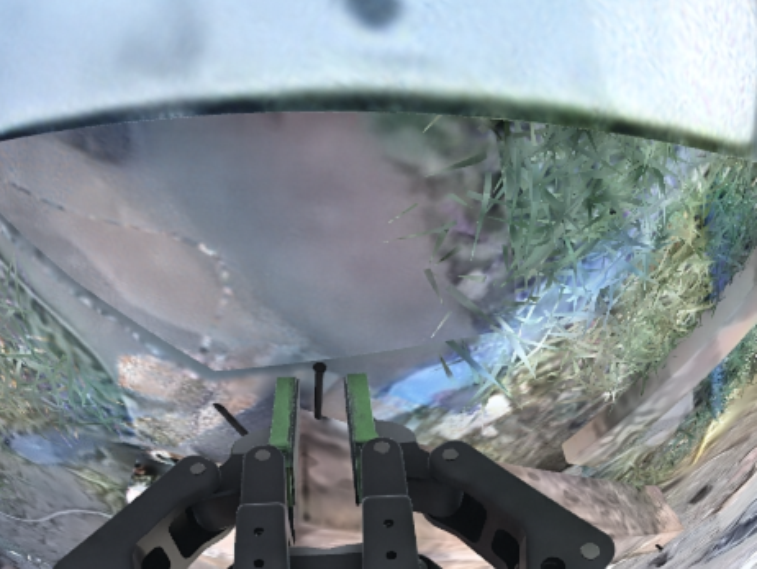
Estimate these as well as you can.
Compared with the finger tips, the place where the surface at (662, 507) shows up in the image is lower.
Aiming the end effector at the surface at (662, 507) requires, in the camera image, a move down.
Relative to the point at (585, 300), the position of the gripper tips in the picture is lower.
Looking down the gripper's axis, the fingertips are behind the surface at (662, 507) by 2 centimeters.
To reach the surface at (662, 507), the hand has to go right.
